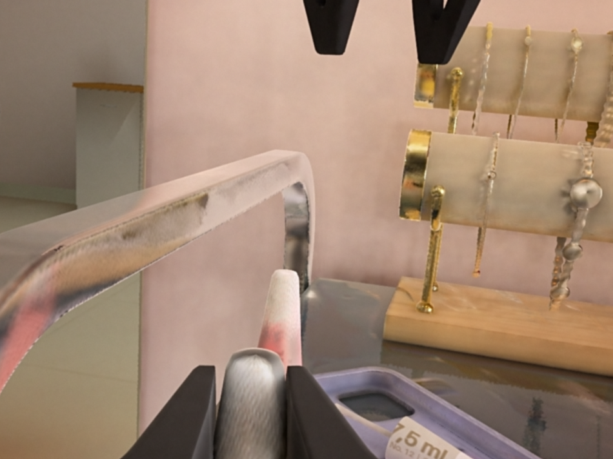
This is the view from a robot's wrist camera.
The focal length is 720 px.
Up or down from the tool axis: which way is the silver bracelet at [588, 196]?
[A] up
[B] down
B
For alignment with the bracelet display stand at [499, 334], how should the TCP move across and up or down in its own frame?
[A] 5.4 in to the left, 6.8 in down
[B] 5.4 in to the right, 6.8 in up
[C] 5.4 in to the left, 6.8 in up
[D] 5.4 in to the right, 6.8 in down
D
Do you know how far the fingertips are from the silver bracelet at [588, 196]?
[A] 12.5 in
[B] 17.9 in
A
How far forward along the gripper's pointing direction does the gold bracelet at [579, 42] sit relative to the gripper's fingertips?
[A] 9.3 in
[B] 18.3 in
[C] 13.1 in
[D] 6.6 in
C
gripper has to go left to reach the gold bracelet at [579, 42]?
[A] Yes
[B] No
B
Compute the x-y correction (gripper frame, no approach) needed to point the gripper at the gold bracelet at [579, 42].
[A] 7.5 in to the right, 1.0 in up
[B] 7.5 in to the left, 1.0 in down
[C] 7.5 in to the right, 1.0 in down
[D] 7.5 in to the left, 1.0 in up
C
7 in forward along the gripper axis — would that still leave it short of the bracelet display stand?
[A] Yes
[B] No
A
